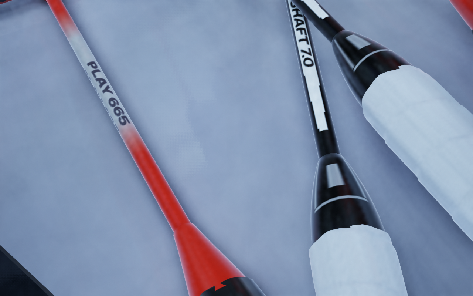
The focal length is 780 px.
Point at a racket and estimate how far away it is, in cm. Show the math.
Position in the image: (432, 147)
Opposite edges: (373, 127), (431, 77)
Apparent size = √((431 - 373)² + (127 - 77)²) = 77 px
Real size ≈ 2.4 cm
Distance from the camera = focal length × real size / apparent size = 780 × 2.4 / 77 = 24.3 cm
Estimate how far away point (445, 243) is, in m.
0.256
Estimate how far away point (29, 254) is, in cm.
30.3
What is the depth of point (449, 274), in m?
0.248
